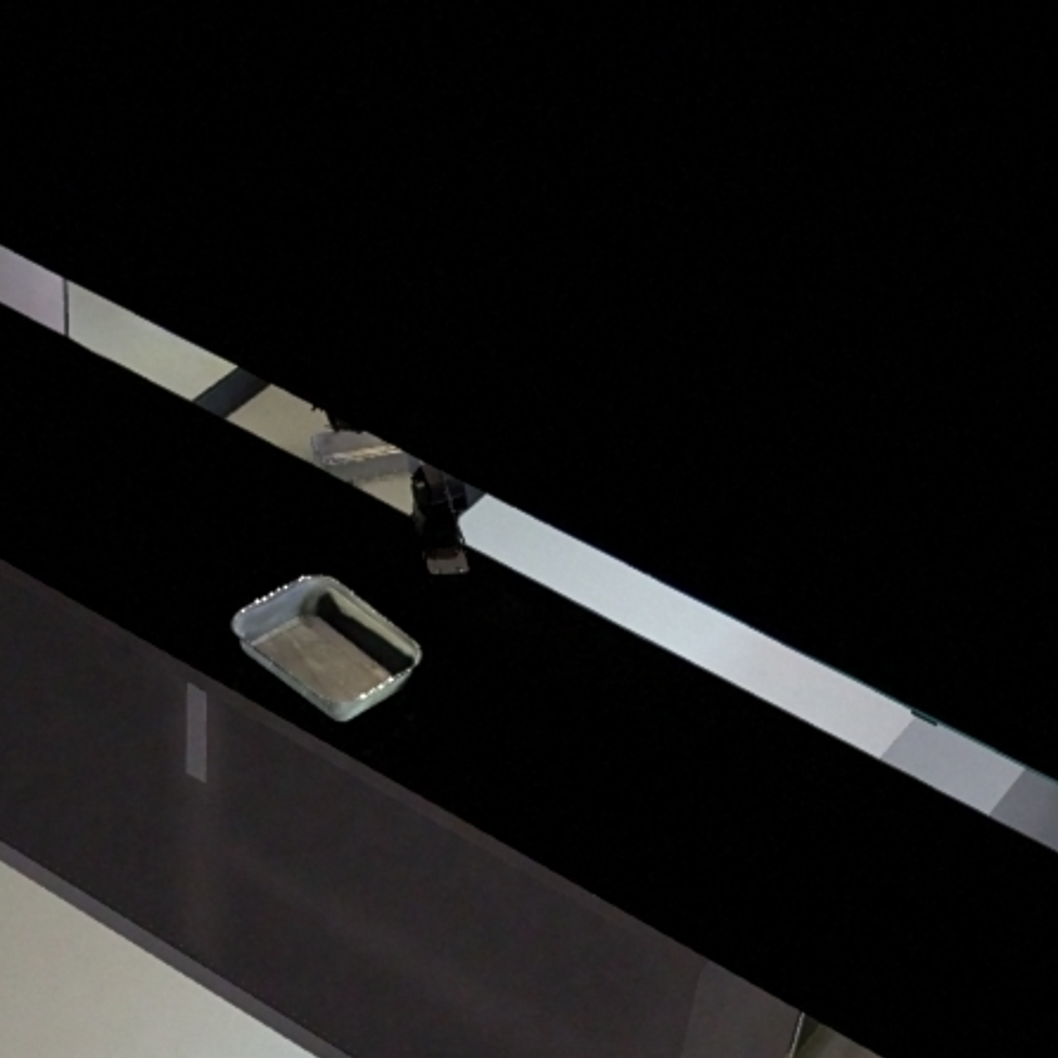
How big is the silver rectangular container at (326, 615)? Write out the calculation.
Physical span ≈ 28.7 cm
Edge pixels: (265, 597), (393, 694)
Span in the image = sqrt((393 - 265)^2 + (694 - 597)^2) = 161 px
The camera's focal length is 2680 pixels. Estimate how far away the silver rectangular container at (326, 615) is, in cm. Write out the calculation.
Depth = focal length * physical span / span in the image = 2680 * 28.7 / 161 = 477.7 cm
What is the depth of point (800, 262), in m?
3.29
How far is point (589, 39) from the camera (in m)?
3.29
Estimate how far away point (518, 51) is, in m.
3.37
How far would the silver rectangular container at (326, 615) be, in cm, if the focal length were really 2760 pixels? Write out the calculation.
Depth = focal length * physical span / span in the image = 2760 * 28.7 / 161 = 492.0 cm
